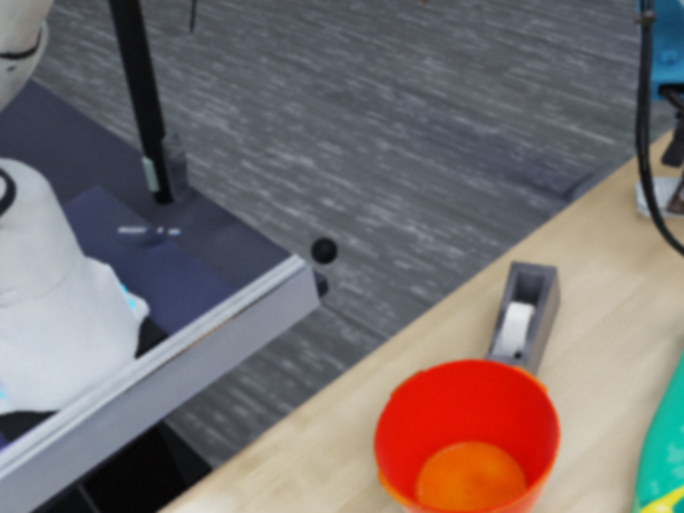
Depth-wise, which is further back, the large red cup near (492, 468) or pixel (221, 308)?
[A] the large red cup near (492, 468)
[B] pixel (221, 308)
[B]
the depth at the tape roll near (514, 331)?
[A] 72.3 cm
[B] 22.0 cm
[C] 39.9 cm
[A]
Is it pixel (229, 239) or pixel (296, 418) that's farther from the camera?
[A] pixel (296, 418)
[B] pixel (229, 239)
[B]
Find the depth of pixel (673, 12).
[A] 48.4 cm
[B] 74.7 cm
[C] 115.2 cm
[D] 177.8 cm
[B]
